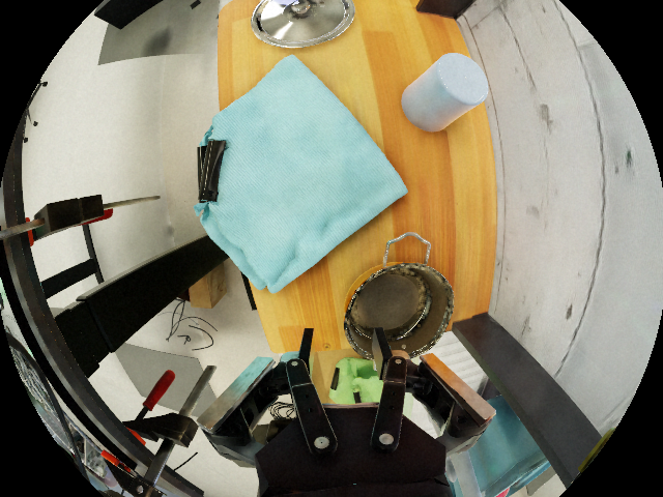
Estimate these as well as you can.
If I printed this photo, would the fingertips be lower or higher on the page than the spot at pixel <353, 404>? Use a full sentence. The fingertips are higher in the photo.
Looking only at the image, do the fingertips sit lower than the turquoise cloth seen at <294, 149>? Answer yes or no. Yes.
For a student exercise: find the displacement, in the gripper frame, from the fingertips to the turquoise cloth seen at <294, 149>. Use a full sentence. The three-part move needed to put the fingertips on the turquoise cloth seen at <294, 149> is 38 millimeters left, 140 millimeters up and 29 millimeters forward.
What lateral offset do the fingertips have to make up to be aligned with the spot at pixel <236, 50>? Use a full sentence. The side offset from the fingertips to the spot at pixel <236, 50> works out to 98 millimeters left.
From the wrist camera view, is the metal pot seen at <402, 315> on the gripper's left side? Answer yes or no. no
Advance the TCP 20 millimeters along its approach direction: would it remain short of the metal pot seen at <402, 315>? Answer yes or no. yes
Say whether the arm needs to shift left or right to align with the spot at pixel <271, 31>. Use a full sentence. Relative to the end effector, the spot at pixel <271, 31> falls on the left.
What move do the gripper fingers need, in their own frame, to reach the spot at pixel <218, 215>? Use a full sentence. Expressed in the hand's own frame, the displacement to the spot at pixel <218, 215> is 100 millimeters left, 91 millimeters up and 21 millimeters forward.
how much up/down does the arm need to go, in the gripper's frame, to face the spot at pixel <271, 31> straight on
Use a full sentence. From the hand camera's perspective, the spot at pixel <271, 31> is offset from the gripper centerline by 266 millimeters up.
